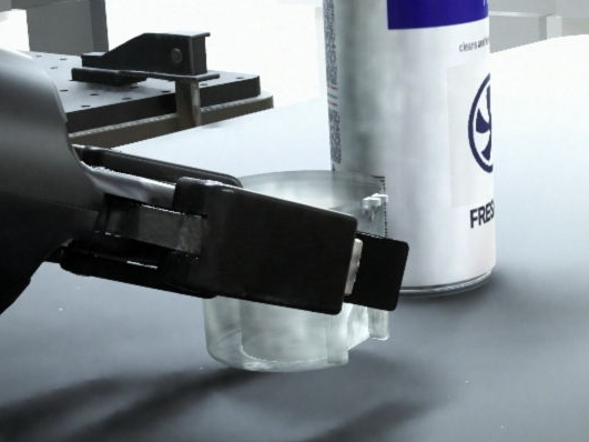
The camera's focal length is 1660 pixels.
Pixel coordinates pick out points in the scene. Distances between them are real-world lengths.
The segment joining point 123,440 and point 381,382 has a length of 8.5 cm.
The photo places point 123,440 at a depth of 47.9 cm.
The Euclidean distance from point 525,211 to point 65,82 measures 41.4 cm.
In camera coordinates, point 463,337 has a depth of 55.4 cm.
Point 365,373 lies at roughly 52.3 cm from the camera.
